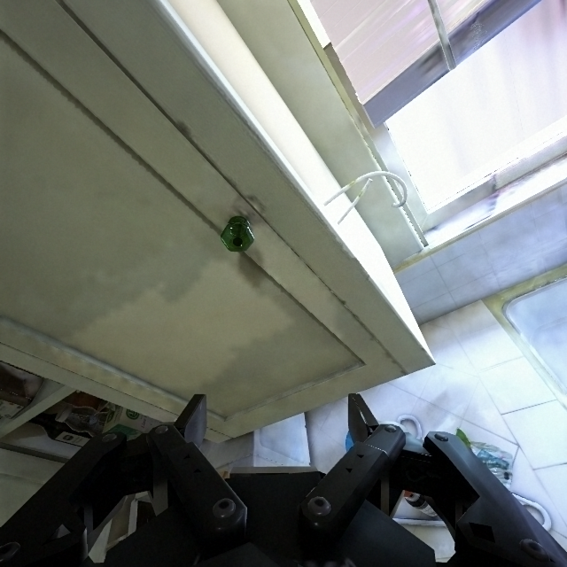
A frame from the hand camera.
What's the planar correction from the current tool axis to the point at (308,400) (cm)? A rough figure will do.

right by 5cm, down by 16cm

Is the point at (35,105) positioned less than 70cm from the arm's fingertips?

yes

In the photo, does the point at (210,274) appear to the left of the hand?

yes

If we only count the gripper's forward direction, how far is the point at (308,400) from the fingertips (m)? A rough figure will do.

~0.35m

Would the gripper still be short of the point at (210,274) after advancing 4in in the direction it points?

yes

